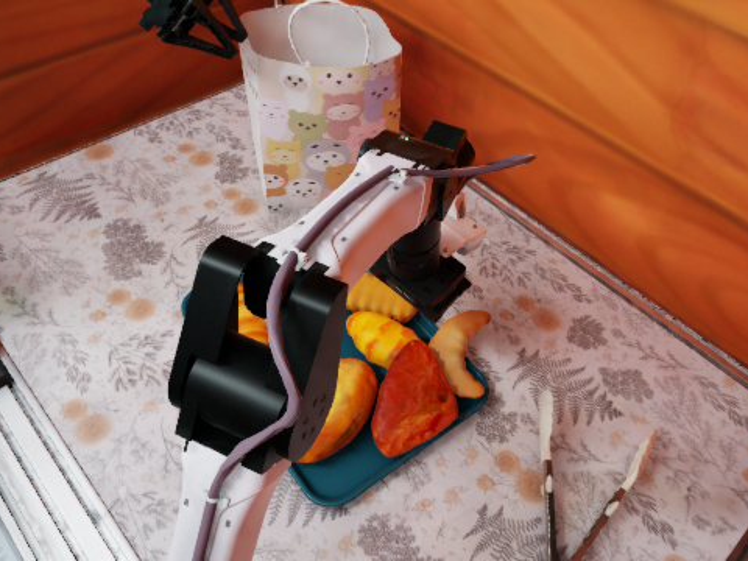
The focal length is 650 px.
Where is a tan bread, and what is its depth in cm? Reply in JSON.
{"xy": [465, 384], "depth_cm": 81.4}
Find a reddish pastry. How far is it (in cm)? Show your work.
Location: (426, 395)
Edge pixels: (374, 414), (445, 375)
Size in pixels = sqrt((445 - 374)^2 + (414 - 375)^2) = 81 px
Actual size: about 10.1 cm
Depth = focal length * actual size / size in pixels = 650 * 10.1 / 81 = 81.0 cm
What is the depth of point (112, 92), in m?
1.160
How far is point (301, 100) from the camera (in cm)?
87.3
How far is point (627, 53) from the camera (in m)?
0.825
